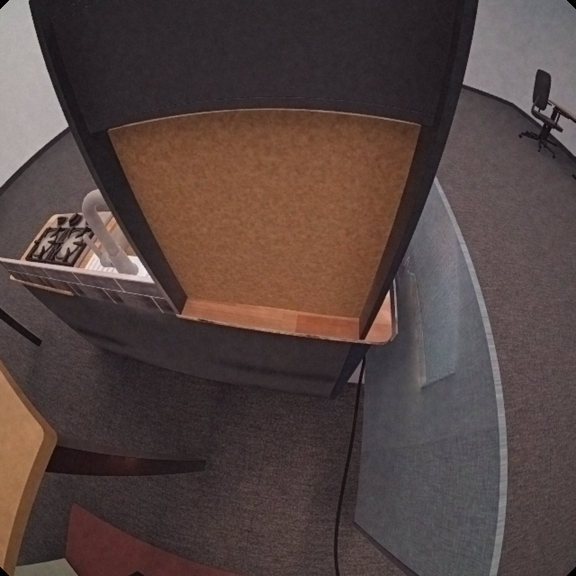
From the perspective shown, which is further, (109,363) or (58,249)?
(109,363)

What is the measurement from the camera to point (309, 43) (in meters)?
0.133

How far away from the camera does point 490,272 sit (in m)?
1.168

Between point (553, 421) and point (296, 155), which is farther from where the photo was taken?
point (553, 421)

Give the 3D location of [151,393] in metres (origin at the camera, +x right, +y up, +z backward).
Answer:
(-0.508, -0.394, -0.893)

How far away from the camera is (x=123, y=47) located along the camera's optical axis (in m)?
0.132

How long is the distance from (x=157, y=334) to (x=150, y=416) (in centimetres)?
44.2

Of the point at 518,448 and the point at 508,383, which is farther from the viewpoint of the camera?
the point at 508,383

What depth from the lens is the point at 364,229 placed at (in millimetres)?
304

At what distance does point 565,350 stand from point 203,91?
171.4cm

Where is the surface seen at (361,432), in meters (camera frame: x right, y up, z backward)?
(0.243, -0.479, -0.809)

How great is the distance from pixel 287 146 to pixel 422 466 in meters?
0.515

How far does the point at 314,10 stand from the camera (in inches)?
4.41

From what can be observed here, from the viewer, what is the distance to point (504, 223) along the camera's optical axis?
1.391 metres

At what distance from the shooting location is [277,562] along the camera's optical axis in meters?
0.556

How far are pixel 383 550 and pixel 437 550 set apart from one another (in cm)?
24.2

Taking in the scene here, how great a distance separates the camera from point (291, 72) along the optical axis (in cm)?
15.4
